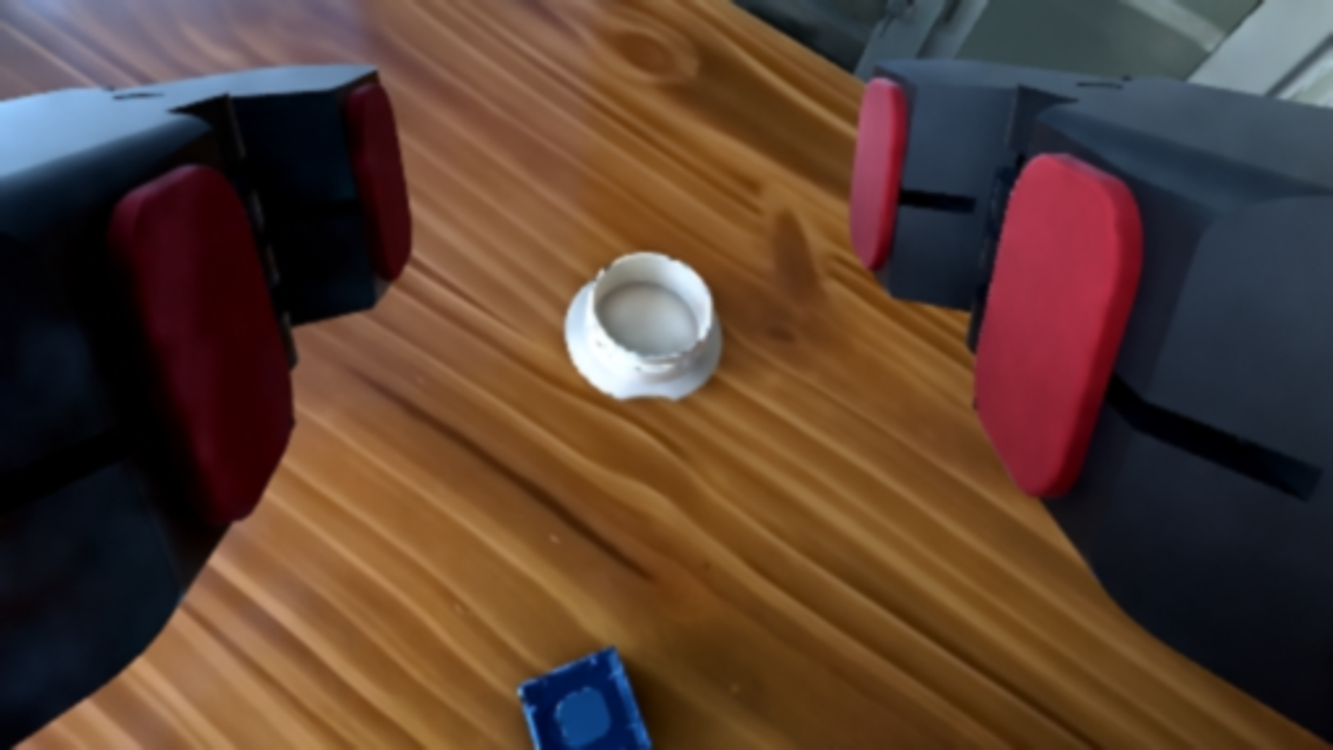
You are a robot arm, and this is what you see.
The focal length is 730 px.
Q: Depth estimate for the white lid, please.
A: about 31.5 centimetres
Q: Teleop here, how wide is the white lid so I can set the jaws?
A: about 6.8 centimetres
